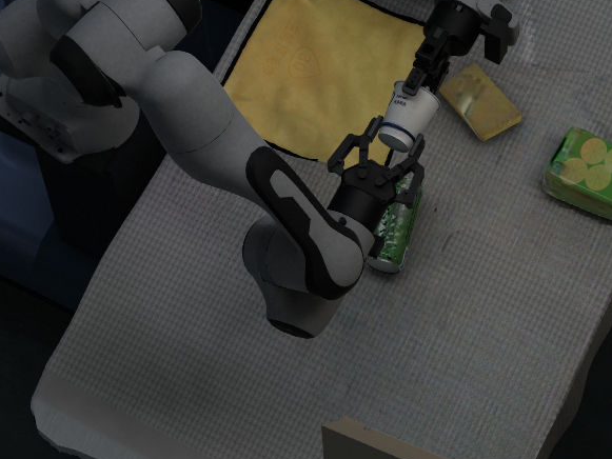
What's the depth of the spot at pixel 336,184 in this frame, in metres?

around 4.75 metres

Is distance camera to the yellow sponge at pixel 467,94 smaller than 8 metres? (Y/N)

Y

How far back from the lens is the white cup at pixel 417,114, in metres?

around 4.47 metres

What's the range from the camera to the spot at pixel 307,370, in metres?

around 4.64 metres

